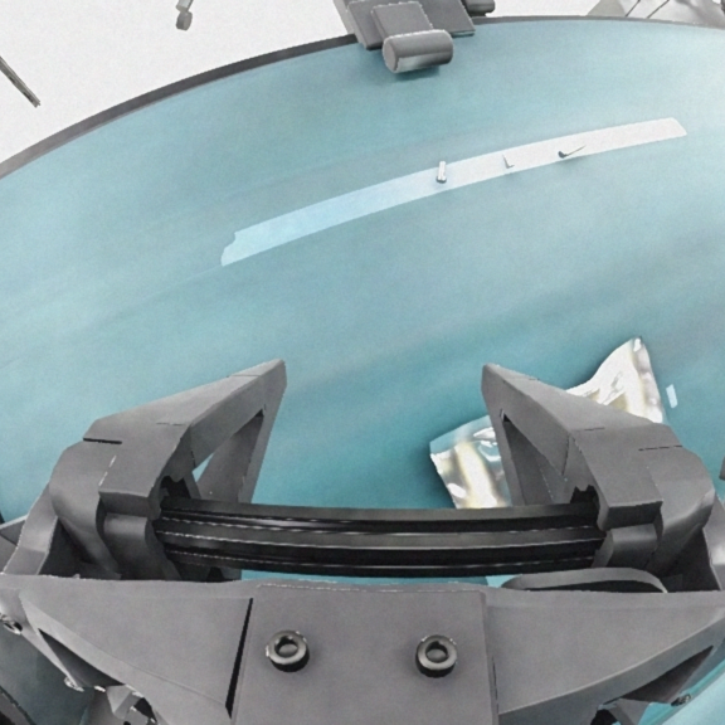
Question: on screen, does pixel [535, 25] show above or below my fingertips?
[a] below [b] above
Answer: b

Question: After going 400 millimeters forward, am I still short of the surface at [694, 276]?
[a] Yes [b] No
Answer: b

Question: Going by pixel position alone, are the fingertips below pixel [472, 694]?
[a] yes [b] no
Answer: b

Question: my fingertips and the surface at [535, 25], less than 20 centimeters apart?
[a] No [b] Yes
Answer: a

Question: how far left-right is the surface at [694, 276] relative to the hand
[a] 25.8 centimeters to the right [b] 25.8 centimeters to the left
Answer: a

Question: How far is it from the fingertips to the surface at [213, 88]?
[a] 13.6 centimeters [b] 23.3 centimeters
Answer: b

